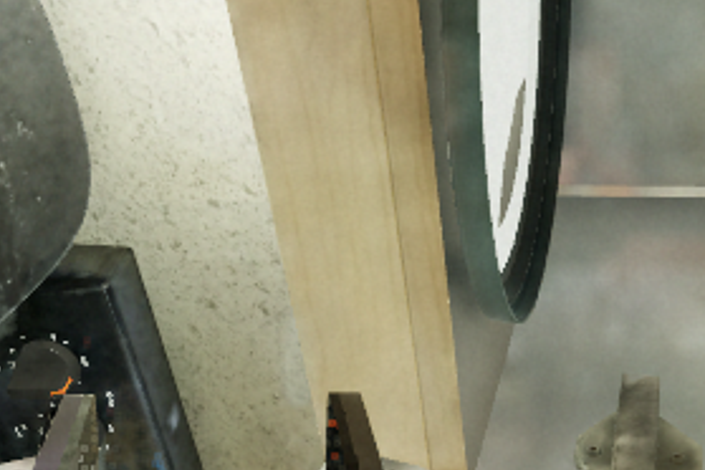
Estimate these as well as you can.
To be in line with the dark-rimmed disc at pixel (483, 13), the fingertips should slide 10.9 centimeters to the right.
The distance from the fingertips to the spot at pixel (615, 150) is 44.9 centimeters.
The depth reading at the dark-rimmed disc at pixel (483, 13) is 35.1 centimeters.
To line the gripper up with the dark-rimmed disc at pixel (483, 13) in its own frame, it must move 8.4 centimeters up.
